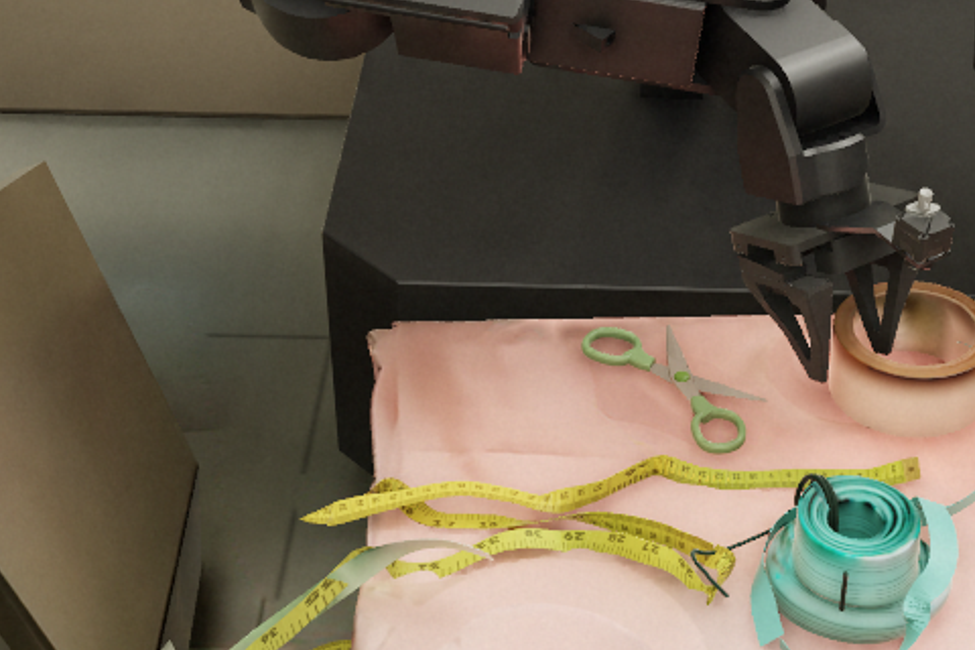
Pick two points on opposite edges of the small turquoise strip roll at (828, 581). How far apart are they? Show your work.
True span ~ 8.9 cm
Opposite edges: (825, 477), (830, 639)
Span in the image = sqrt((830 - 825)**2 + (639 - 477)**2) = 162 px
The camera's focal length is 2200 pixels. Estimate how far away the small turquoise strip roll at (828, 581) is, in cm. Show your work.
Distance = focal length * true span / span in the image = 2200 * 8.9 / 162 = 120.9 cm
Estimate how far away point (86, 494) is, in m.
1.44
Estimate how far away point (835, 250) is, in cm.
129.4
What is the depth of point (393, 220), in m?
1.63
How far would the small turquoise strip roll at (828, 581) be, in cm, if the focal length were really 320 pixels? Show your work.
Distance = focal length * true span / span in the image = 320 * 8.9 / 162 = 17.6 cm
